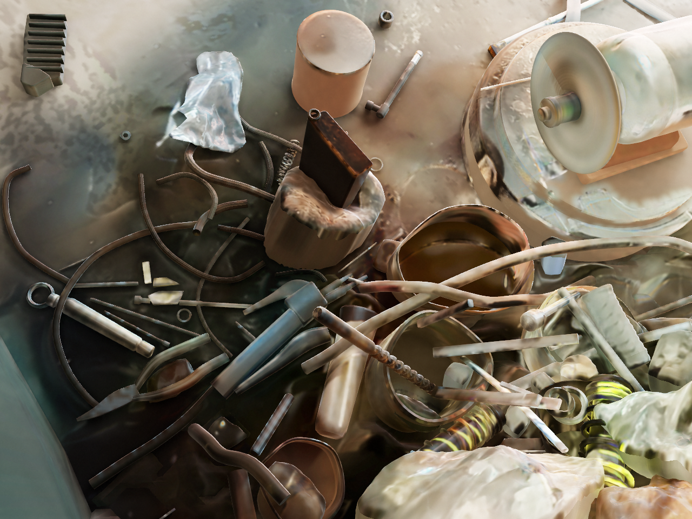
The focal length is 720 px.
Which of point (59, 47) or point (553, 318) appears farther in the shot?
point (59, 47)

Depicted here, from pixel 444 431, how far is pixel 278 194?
1.407ft

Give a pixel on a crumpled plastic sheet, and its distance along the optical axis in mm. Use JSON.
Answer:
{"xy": [215, 116], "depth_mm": 1169}

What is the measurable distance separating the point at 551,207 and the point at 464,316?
218 millimetres

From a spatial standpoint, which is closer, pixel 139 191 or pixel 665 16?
pixel 139 191

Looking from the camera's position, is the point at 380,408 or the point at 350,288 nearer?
the point at 380,408

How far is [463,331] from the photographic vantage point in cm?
95.6

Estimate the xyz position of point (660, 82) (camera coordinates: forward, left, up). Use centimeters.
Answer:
(92.5, -40.4, 22.7)

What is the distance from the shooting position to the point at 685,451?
2.576 ft

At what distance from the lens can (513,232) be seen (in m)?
1.08

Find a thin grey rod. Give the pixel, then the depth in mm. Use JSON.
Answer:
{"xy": [119, 308], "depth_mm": 1063}

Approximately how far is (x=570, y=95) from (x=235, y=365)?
0.59 meters

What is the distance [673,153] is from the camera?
1.14 metres

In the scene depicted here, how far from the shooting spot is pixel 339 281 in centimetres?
108.8

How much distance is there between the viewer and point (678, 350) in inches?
36.45

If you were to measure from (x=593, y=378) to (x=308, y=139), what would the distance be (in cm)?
50.6

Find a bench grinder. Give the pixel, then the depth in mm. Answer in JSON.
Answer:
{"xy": [581, 88], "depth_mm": 946}

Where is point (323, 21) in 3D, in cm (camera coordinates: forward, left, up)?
(112.9, 3.6, 37.4)

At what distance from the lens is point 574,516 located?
0.77m

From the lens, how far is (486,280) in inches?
43.32
